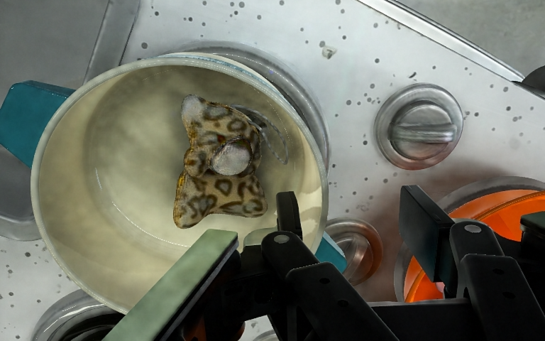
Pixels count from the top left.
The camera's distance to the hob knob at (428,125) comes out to 0.245 m.
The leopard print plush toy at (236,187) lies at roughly 0.217 m from the camera.
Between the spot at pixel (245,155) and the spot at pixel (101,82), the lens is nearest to the spot at pixel (101,82).
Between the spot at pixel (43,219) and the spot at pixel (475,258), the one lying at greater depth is the spot at pixel (43,219).
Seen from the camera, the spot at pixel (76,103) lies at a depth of 0.165 m.
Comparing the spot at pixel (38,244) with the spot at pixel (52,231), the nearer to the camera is the spot at pixel (52,231).
